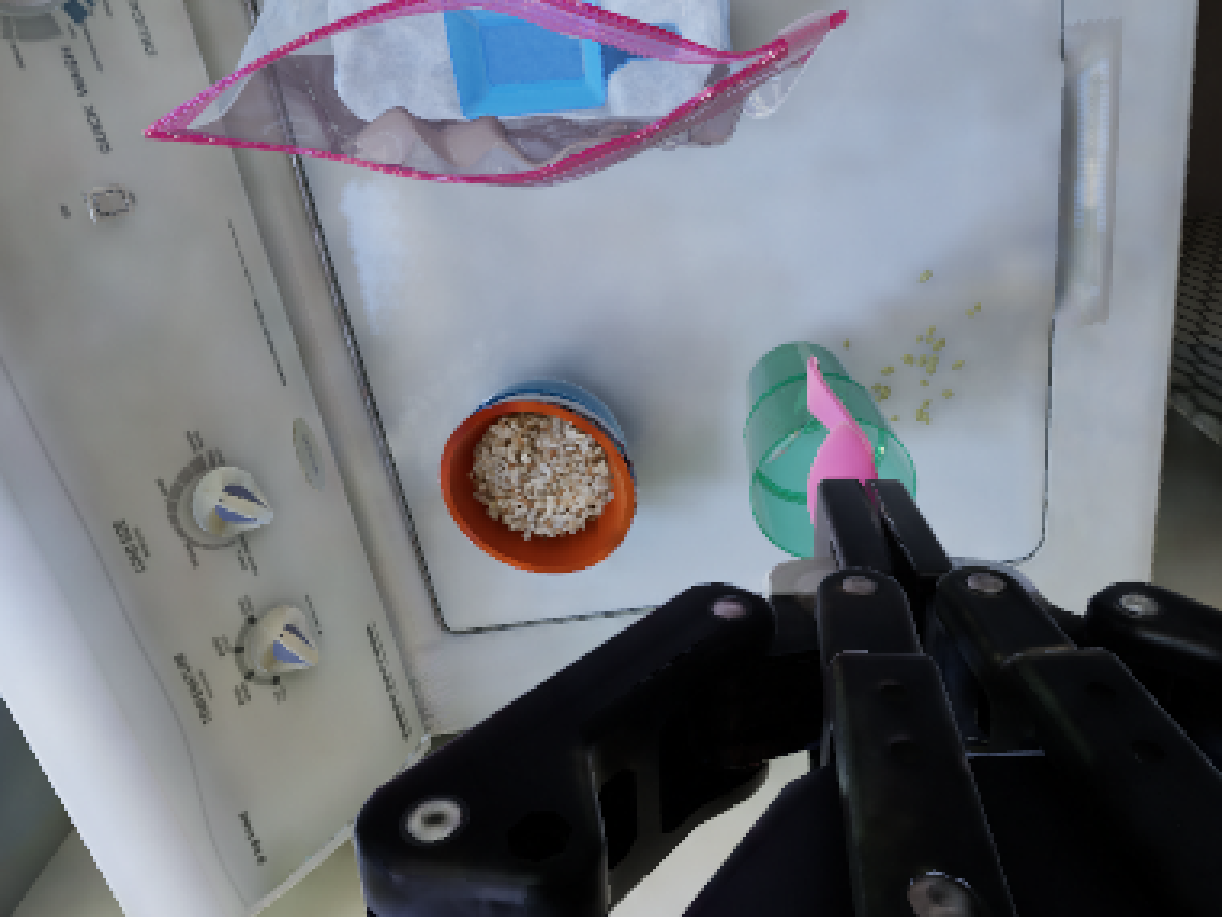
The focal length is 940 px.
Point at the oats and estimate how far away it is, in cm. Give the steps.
Location: (554, 464)
Edge pixels: (482, 434), (598, 515)
Apparent span = √((598 - 482)² + (515 - 434)²) = 141 px
Real span ≈ 8.6 cm
Depth = focal length · real span / apparent span = 940 · 8.6 / 141 = 57.3 cm
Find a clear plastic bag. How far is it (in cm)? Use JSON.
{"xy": [381, 56], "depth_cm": 49.5}
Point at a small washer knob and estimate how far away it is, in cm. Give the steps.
Location: (217, 509)
Edge pixels: (196, 518), (256, 488)
Apparent span = √((256 - 196)² + (518 - 488)²) = 67 px
Real span ≈ 3.5 cm
Depth = focal length · real span / apparent span = 940 · 3.5 / 67 = 49.1 cm
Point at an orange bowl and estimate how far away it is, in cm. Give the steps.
Location: (548, 555)
Edge pixels: (440, 487), (632, 487)
Apparent span = 632 - 440 = 192 px
Real span ≈ 11.3 cm
Depth = focal length · real span / apparent span = 940 · 11.3 / 192 = 55.3 cm
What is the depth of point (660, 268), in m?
0.57
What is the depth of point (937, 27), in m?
0.52
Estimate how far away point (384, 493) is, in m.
0.64
